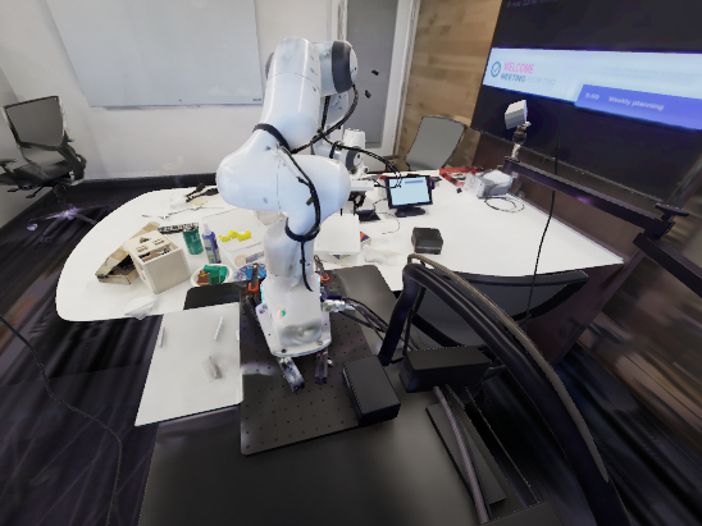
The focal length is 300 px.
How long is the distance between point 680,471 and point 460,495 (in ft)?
5.438

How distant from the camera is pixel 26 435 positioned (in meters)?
1.278

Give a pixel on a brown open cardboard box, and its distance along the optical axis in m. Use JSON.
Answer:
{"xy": [124, 275], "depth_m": 1.026}

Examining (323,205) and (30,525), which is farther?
(30,525)

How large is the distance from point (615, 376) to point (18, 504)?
9.526 ft

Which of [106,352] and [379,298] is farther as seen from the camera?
[106,352]

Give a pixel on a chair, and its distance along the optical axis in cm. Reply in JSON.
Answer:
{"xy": [442, 142], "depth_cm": 255.8}

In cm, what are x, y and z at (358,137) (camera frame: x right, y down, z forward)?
(1.5, -46.5, 105.1)

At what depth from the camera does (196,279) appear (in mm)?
1093

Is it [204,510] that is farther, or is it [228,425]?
[228,425]

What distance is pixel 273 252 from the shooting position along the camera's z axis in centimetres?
59.6

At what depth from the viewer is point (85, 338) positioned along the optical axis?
1704 mm

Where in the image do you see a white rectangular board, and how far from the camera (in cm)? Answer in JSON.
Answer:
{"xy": [188, 383], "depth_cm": 61.6}

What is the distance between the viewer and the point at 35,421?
132.6cm

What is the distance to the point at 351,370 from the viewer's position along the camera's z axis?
24.26 inches

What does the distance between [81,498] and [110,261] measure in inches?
39.05

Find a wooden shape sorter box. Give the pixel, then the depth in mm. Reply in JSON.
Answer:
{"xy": [163, 279], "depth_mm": 1014}

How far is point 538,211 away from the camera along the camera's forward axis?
5.796 feet

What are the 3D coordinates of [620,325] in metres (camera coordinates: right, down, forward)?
(1.455, 0.321, 1.751)

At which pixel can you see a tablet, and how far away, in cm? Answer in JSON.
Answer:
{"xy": [414, 184], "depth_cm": 161.0}

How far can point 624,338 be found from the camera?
174.3 centimetres

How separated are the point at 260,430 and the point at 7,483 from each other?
1.505 meters
